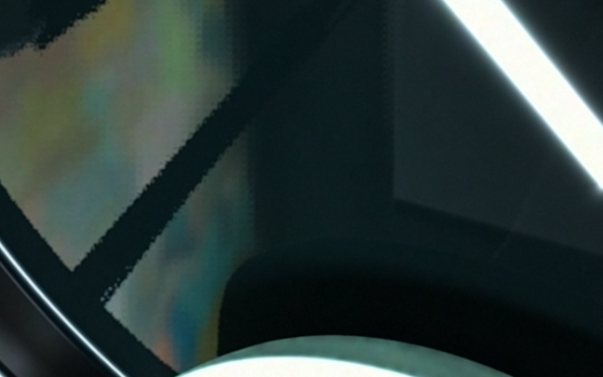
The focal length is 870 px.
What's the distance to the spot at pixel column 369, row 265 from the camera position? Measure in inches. 7.5 inches
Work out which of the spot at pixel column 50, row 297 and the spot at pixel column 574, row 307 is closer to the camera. the spot at pixel column 574, row 307
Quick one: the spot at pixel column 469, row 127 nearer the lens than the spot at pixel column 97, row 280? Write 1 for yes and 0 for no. 1
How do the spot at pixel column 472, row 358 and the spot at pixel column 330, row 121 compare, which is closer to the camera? the spot at pixel column 330, row 121
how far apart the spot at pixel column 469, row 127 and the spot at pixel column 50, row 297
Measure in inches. 6.4 inches
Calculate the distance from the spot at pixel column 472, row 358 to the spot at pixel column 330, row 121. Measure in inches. 2.6 inches
